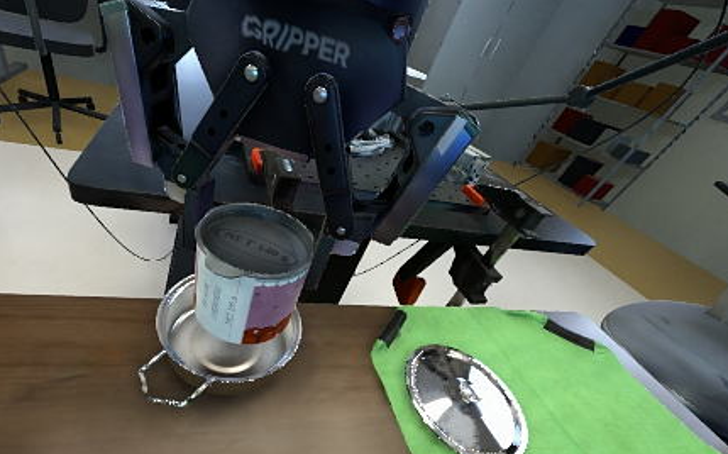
The point at (488, 304) has a depth from the camera of 178 cm.
As the crow flies, the can at (242, 298) to the point at (104, 388) is 11 cm.
Comparing the point at (249, 420) with the silver pot lid at (495, 437), the object at greater depth is the silver pot lid at (495, 437).
Taking depth into account, the point at (457, 385) and the silver pot lid at (495, 437) are 4 cm apart.
The depth of the point at (457, 385) is 26 cm.
